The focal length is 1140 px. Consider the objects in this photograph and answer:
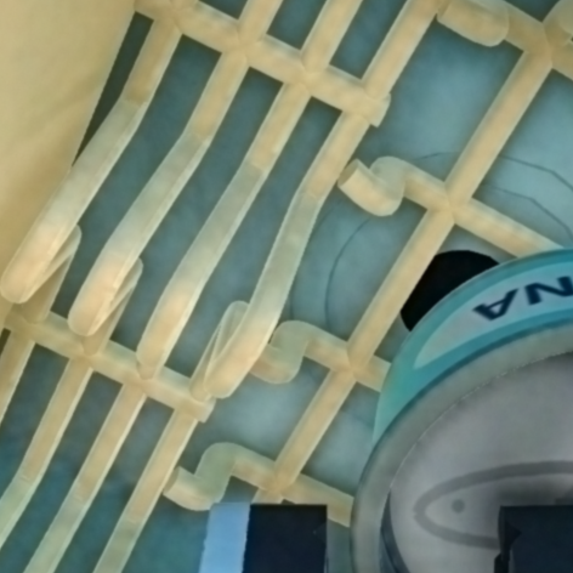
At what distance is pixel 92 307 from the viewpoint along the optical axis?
125 millimetres

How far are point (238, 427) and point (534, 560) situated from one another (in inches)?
2.70

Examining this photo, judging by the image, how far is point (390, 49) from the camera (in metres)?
0.138

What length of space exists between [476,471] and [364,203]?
39 mm

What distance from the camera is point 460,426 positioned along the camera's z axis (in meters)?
0.149

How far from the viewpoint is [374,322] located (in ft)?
0.554

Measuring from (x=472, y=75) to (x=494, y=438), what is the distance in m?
0.050

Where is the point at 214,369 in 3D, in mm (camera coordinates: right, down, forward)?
(-8, 9, 129)

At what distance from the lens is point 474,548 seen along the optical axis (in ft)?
0.515

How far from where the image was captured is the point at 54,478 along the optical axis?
0.611 ft

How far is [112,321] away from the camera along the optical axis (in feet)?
0.511

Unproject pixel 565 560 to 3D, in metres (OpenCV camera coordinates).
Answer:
(0.032, 0.031, 0.127)

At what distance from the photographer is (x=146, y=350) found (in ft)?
0.419

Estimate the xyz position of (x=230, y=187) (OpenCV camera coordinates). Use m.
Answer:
(-0.007, -0.012, 0.141)

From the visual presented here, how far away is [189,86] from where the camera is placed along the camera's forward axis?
162mm
